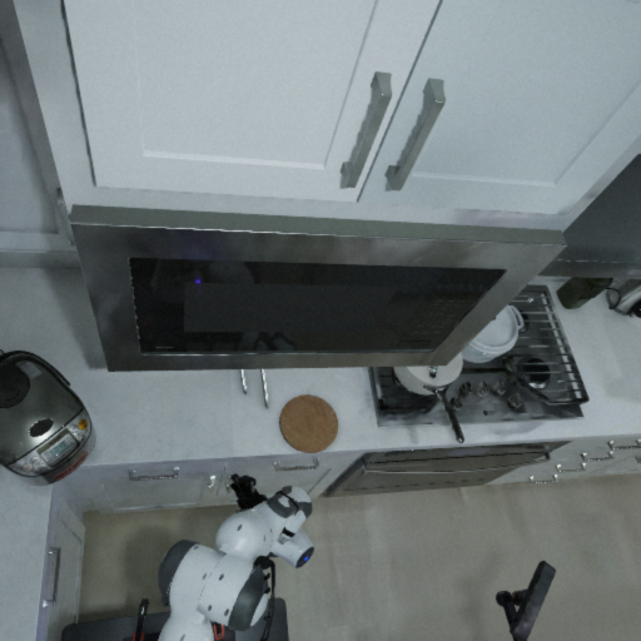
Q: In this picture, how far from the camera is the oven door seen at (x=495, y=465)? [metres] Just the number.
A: 2.20
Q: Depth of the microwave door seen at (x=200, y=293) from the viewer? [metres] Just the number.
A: 0.91
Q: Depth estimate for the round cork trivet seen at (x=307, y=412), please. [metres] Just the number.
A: 1.71
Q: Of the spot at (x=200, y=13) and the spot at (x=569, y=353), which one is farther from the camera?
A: spot at (x=569, y=353)
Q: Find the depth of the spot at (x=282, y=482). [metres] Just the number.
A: 2.11
